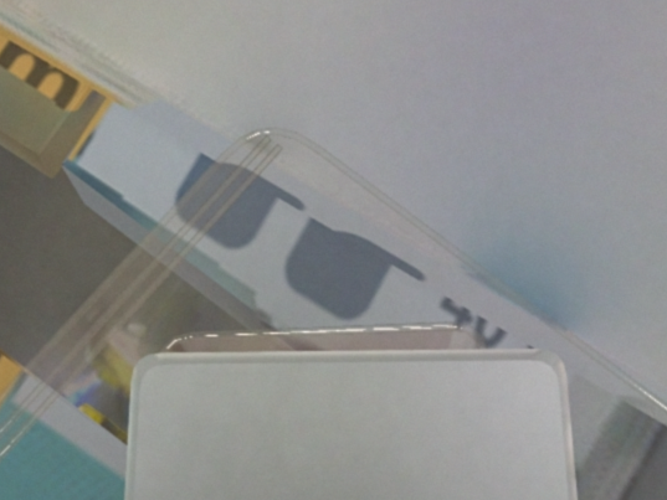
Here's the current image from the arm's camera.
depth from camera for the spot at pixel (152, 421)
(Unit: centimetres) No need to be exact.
About 11 centimetres.
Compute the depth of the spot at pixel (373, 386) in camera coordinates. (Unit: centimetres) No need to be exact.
About 11 centimetres.
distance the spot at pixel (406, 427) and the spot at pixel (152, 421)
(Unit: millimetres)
About 26 millimetres.
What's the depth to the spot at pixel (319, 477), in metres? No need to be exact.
About 0.11 metres.
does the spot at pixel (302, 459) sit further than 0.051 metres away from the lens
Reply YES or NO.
YES.
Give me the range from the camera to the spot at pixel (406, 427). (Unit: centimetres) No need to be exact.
About 11 centimetres.
